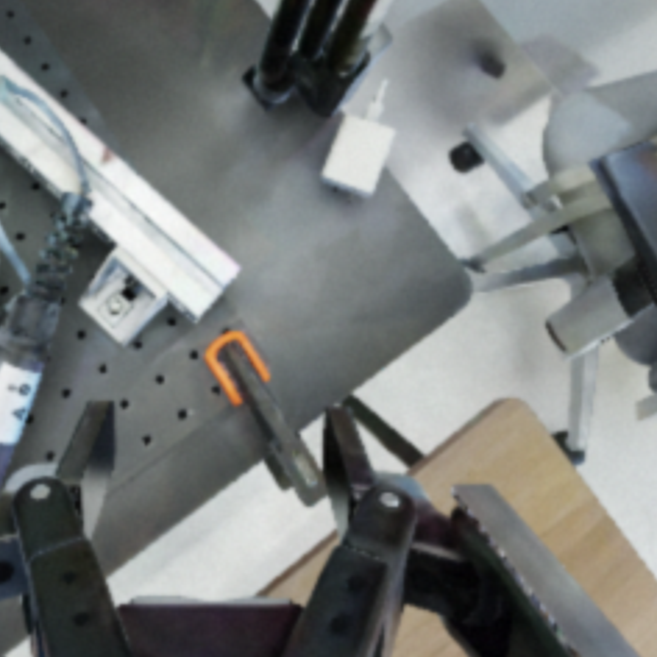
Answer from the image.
The distance from the white charger at (363, 160) to the surface at (627, 215) is 36.8 cm.
The estimated distance from the surface at (524, 254) to the surface at (210, 346) is 113.1 cm.
Relative to the camera, the white charger at (363, 160) sits at a depth of 39.2 cm.
The picture puts the surface at (418, 357) at a depth of 126.4 cm.
Relative to the camera, the surface at (516, 93) sits at a depth of 140.7 cm.
As the crow flies, the surface at (380, 599) to the surface at (418, 357) is 116.2 cm.
